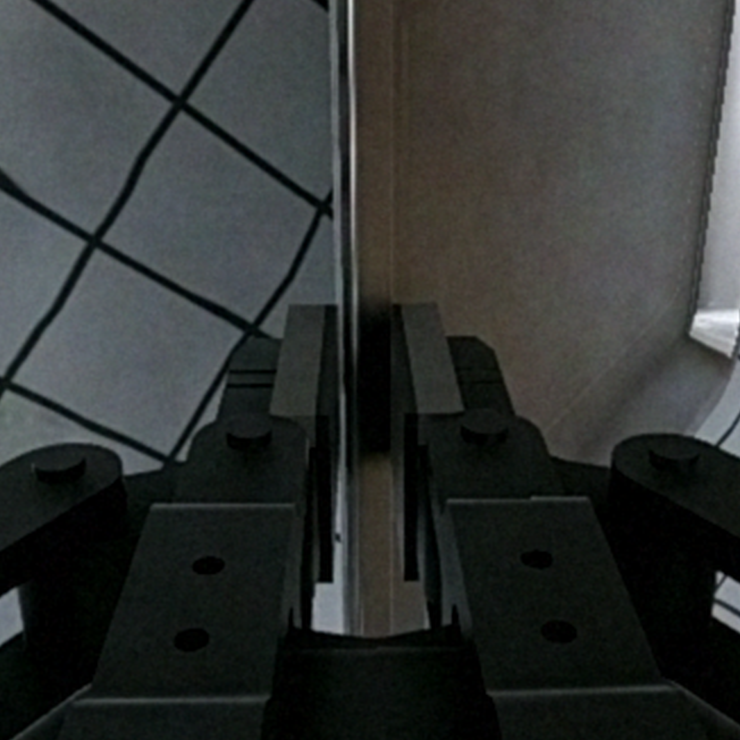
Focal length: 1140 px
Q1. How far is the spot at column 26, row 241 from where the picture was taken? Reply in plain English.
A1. Estimated at 25.1cm.

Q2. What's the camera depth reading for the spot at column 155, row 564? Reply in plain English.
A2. That's 8.9cm.

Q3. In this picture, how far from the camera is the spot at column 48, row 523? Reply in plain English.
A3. Roughly 10.4cm from the viewpoint.

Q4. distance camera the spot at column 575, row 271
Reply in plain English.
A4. Looks like 25.7cm.

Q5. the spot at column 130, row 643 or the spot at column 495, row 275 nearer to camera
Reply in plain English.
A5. Should be the spot at column 130, row 643.

